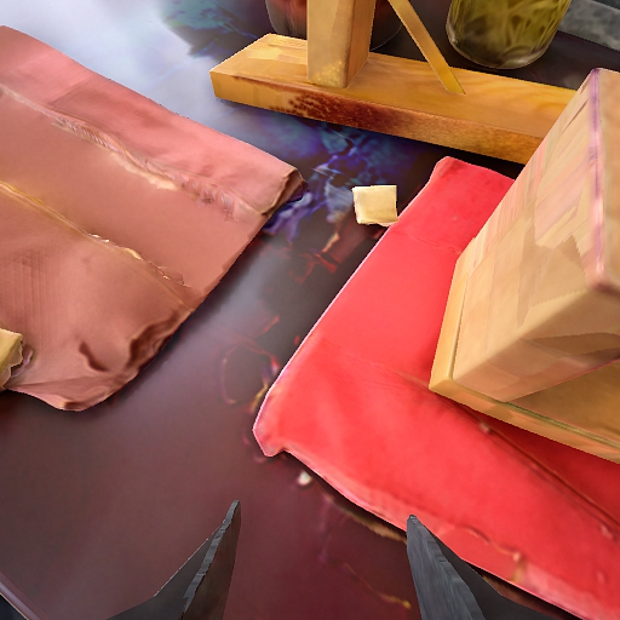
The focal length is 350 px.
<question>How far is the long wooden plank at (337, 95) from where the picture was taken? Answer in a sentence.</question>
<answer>The depth of the long wooden plank at (337, 95) is 18.2 cm.</answer>
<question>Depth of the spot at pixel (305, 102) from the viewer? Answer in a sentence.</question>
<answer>The image puts the spot at pixel (305, 102) at a depth of 19.0 cm.</answer>
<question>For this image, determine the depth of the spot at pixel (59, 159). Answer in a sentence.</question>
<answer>Looking through the camera, the spot at pixel (59, 159) is about 17.8 cm away.</answer>
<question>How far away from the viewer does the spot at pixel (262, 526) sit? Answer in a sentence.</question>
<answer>By my estimate, the spot at pixel (262, 526) is 11.3 cm from the camera.</answer>
